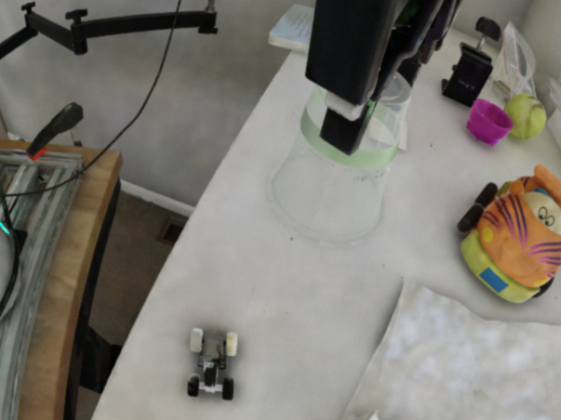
depth at the black clamp at pixel (462, 76):
37 centimeters.
depth at the spot at pixel (555, 40):
43 centimeters.
depth at the orange toy car at pixel (517, 232):
20 centimeters.
depth at the magenta cup at pixel (493, 129):
32 centimeters.
depth at the spot at pixel (441, 138):
34 centimeters.
depth at the tiny toy buggy at pixel (210, 361):
16 centimeters.
the yellow-green tennis ball at pixel (528, 108) range from camera:
33 centimeters.
the spot at pixel (204, 139) depth value:
114 centimeters.
